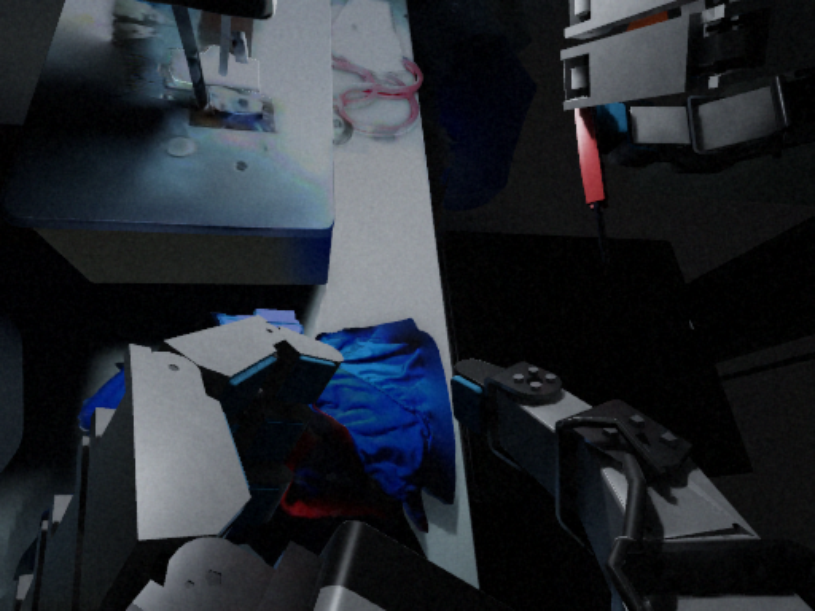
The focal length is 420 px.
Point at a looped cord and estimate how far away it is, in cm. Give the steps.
Pixel: (414, 66)
Opposite edges: (374, 82), (404, 130)
Size in the image = √((404 − 374)² + (130 − 82)²) = 57 px
Physical size ≈ 6.2 cm
Distance from the camera = focal length × physical size / size in the image = 420 × 6.2 / 57 = 45.7 cm
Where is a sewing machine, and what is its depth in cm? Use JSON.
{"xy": [161, 261], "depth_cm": 30.4}
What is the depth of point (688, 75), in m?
0.166
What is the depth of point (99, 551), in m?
0.083
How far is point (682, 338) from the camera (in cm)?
80.5
